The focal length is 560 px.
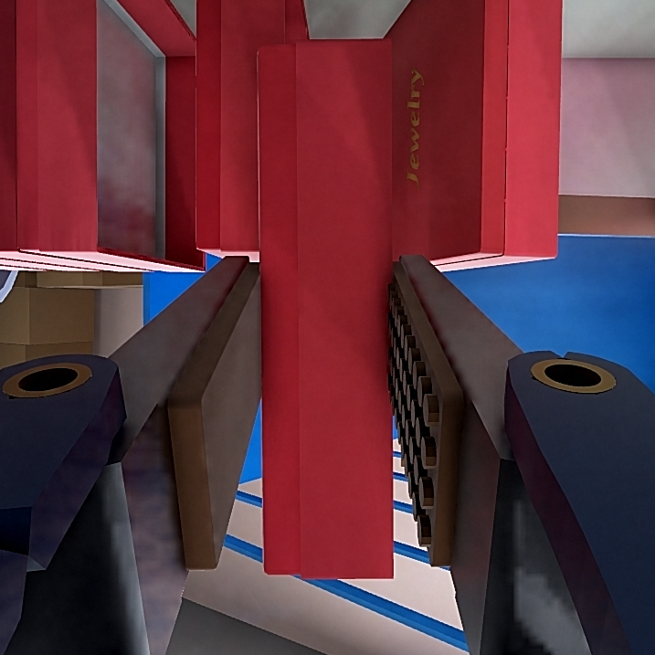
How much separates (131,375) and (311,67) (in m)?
0.062

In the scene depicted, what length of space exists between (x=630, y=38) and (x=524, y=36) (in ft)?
0.327

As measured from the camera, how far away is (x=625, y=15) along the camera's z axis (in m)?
0.192

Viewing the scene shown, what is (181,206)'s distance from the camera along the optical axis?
0.235 metres

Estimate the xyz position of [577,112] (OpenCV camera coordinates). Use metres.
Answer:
(0.103, -0.089, 0.228)

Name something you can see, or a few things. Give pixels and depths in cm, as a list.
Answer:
- red box [346,460]: 9.4 cm

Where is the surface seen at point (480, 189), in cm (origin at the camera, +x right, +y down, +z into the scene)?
(3.9, -3.5, 14.2)

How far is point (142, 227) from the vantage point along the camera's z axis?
0.732 ft

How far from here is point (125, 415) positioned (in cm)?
4.5

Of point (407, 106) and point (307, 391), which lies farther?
point (407, 106)

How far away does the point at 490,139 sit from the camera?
0.464 ft

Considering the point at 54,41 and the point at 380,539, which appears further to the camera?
the point at 54,41

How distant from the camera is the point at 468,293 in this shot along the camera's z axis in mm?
839

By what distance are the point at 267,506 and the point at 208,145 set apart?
0.089 m

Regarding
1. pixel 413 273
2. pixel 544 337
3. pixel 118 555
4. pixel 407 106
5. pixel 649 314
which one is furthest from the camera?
pixel 544 337

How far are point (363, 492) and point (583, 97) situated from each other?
0.677ft

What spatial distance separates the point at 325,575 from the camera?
96 mm

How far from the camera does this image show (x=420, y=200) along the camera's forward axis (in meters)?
0.179
